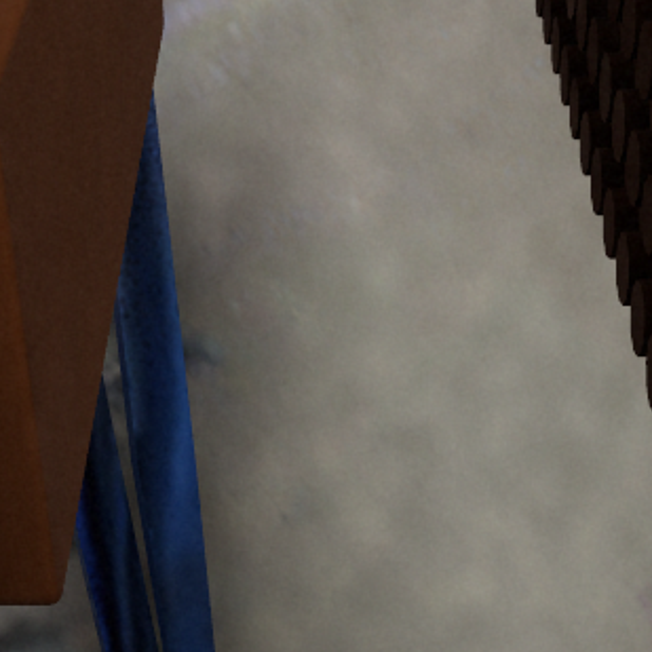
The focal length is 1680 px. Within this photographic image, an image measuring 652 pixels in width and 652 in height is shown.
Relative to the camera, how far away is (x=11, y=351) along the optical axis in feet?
0.172

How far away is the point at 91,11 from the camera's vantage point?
0.070 meters

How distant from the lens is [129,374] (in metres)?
0.166

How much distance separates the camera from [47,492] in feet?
0.185

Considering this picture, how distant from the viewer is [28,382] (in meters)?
0.053

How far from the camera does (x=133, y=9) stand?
0.086 meters

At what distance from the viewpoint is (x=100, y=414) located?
165 millimetres

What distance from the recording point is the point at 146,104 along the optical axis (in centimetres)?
9.1
